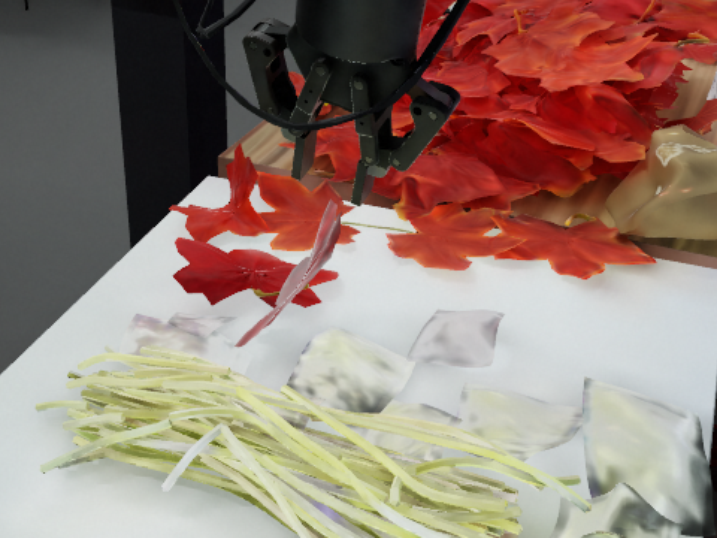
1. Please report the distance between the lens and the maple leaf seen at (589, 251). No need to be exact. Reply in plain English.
The distance from the camera to the maple leaf seen at (589, 251) comes out to 96 centimeters.
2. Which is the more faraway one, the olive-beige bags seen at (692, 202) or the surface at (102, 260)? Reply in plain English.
Comparing the olive-beige bags seen at (692, 202) with the surface at (102, 260), the object at greater depth is the surface at (102, 260).
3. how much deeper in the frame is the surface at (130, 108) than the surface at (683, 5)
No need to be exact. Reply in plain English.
Subtracting the depth of the surface at (683, 5) from that of the surface at (130, 108) gives 67 centimeters.
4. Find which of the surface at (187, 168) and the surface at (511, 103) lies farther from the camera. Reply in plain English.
For the surface at (187, 168) versus the surface at (511, 103), the deeper object is the surface at (187, 168).
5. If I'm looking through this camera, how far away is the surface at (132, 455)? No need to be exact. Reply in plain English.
From the lens, the surface at (132, 455) is about 71 centimeters away.
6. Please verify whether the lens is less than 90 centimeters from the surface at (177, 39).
nope
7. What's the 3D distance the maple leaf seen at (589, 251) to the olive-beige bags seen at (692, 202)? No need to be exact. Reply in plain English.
The distance from the maple leaf seen at (589, 251) to the olive-beige bags seen at (692, 202) is 9 centimeters.
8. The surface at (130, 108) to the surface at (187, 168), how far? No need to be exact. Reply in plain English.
The distance of the surface at (130, 108) from the surface at (187, 168) is about 13 centimeters.
